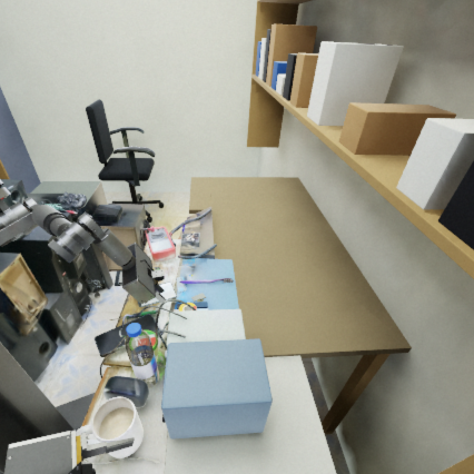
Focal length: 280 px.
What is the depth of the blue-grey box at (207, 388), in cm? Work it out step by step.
True size ≈ 20.3 cm
Edges: (162, 391), (269, 384)
Apparent size = √((269 - 162)² + (391 - 384)²) = 107 px
Distance = focal length × true size / apparent size = 280 × 20.3 / 107 = 53.1 cm
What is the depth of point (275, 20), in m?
1.657
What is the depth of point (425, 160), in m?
0.430
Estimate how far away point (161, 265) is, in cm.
102.0
